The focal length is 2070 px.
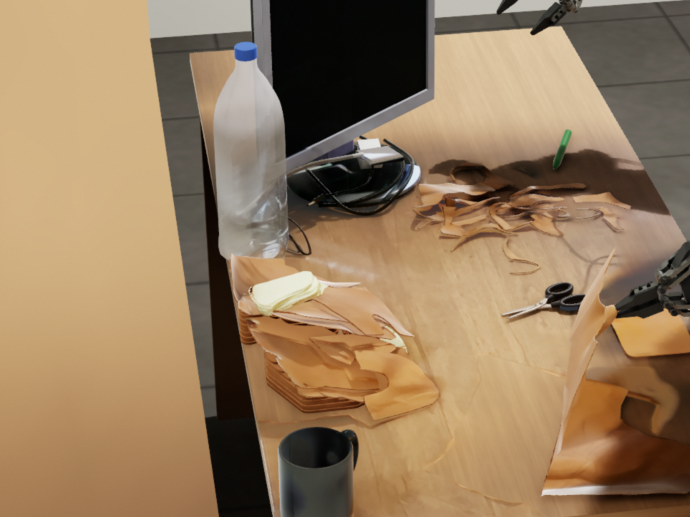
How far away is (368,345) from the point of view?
8.695 ft

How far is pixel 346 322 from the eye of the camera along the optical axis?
2.645 metres

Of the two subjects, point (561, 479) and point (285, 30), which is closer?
point (561, 479)

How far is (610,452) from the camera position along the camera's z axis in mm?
2496

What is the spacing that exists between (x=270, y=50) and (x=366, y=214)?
11.69 inches

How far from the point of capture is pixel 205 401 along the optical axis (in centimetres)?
395.0

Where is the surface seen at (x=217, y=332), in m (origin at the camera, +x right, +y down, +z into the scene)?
(-0.233, 0.135, 3.796)

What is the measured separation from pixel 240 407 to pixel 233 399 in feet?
0.077

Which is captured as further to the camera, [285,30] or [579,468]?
[285,30]

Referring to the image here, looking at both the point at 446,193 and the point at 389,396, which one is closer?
the point at 389,396

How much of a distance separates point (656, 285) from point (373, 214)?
27.55 inches

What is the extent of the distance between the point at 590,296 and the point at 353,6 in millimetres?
682

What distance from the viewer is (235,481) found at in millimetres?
3723

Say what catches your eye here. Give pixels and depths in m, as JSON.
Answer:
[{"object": "black mug", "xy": [326, 483], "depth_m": 2.320}, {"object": "large orange leather sheet", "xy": [620, 454], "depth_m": 2.492}, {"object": "white adapter", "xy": [373, 145], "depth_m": 3.110}, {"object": "clear plastic water bottle", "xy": [237, 146], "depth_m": 2.802}, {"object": "brown leather scrap", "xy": [495, 179], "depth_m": 3.122}]

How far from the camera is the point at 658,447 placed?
8.210 feet

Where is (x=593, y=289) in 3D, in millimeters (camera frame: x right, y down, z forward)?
(309, 38, 2566)

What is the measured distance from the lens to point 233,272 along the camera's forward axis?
2696mm

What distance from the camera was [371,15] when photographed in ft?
10.001
